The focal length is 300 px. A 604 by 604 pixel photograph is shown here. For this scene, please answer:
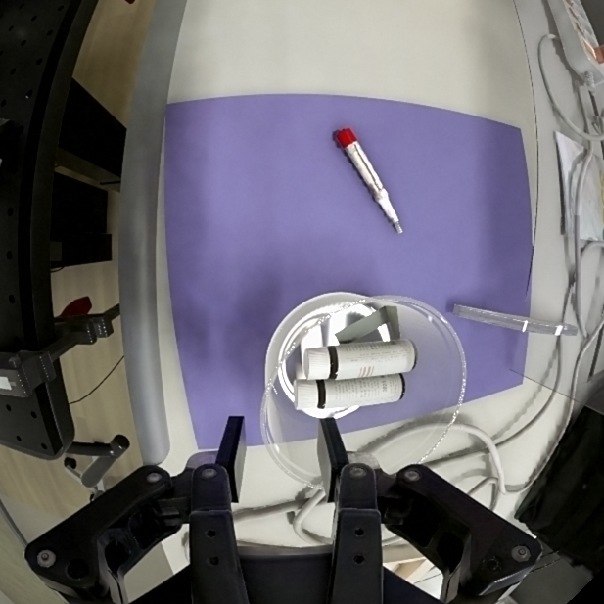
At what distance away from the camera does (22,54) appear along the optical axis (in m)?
0.10

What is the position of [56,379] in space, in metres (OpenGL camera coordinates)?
(-0.192, -0.067, -0.177)

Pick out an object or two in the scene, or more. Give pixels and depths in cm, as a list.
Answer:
- small bottle (370, 386): 19.6 cm
- paper slip (375, 318): 19.7 cm

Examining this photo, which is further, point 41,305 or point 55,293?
point 55,293

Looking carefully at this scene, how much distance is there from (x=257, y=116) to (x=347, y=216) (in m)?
0.09

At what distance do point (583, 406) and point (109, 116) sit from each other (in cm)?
82.9

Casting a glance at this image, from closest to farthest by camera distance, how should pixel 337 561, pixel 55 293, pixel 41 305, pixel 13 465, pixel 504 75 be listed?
pixel 337 561 < pixel 41 305 < pixel 504 75 < pixel 55 293 < pixel 13 465

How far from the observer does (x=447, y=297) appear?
221mm

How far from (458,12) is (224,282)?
1.191 ft

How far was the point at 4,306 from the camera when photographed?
13.5cm

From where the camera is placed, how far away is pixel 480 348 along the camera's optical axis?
0.24m

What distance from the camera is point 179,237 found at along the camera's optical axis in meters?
0.18

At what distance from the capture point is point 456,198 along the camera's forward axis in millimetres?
208

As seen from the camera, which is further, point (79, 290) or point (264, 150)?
point (79, 290)

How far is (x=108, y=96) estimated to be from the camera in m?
0.70

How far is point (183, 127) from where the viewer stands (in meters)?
0.17

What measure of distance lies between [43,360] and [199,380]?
0.358 feet

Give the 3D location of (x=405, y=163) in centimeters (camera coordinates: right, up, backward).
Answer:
(7.8, 9.9, -19.6)
